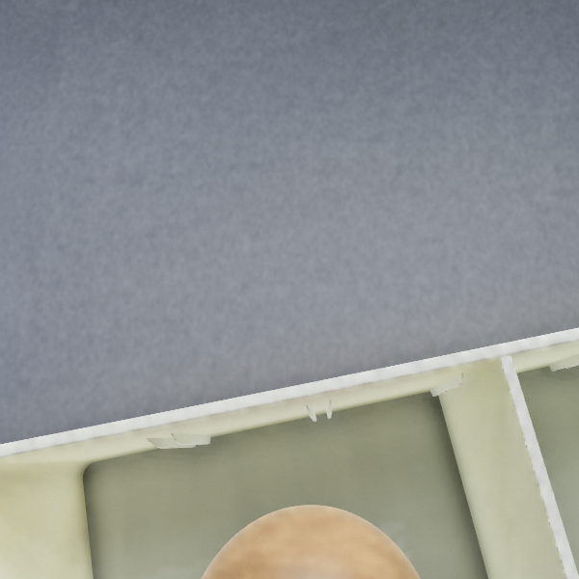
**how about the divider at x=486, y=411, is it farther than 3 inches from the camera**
Yes.

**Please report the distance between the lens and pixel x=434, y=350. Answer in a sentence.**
Its depth is about 7.0 inches.

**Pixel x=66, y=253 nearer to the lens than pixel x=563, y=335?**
No.

